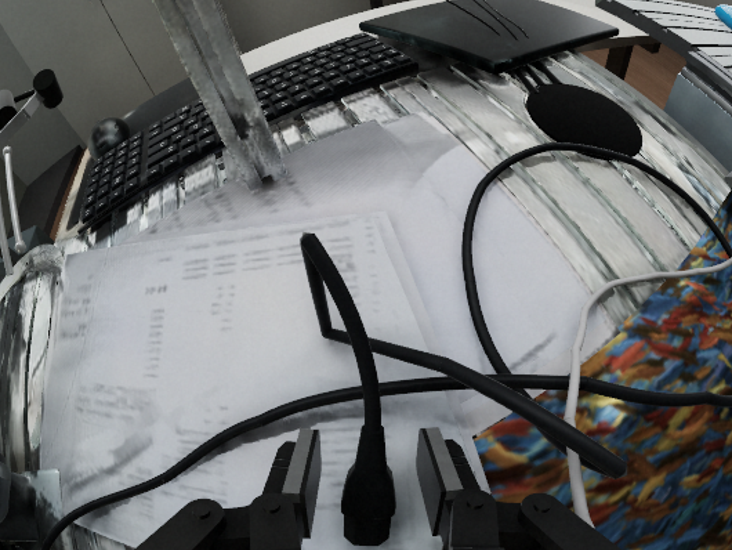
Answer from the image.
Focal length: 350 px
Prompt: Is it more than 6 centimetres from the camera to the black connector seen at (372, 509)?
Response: Yes.

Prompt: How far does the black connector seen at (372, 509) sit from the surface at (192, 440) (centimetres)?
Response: 10.3 centimetres.

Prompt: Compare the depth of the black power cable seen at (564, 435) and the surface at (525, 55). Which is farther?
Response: The surface at (525, 55).

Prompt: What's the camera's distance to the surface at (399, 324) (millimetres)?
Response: 170 millimetres.

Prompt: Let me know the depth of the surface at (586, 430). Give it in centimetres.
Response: 13.3 centimetres.

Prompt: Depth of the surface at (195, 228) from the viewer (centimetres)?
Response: 23.1 centimetres.

